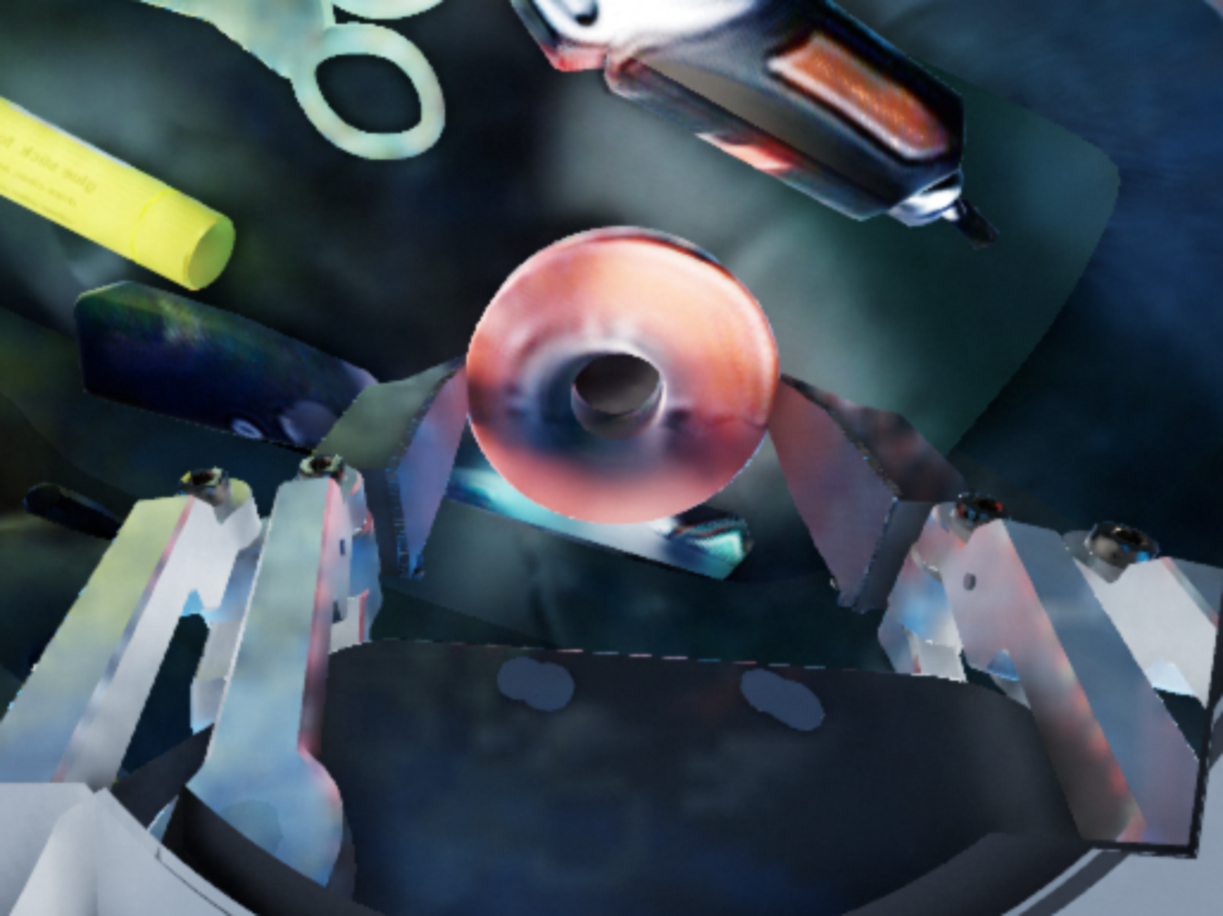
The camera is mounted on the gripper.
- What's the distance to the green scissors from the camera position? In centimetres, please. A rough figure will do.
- The camera is 15 centimetres from the green scissors.
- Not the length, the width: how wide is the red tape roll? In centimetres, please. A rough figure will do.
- 7 centimetres wide.
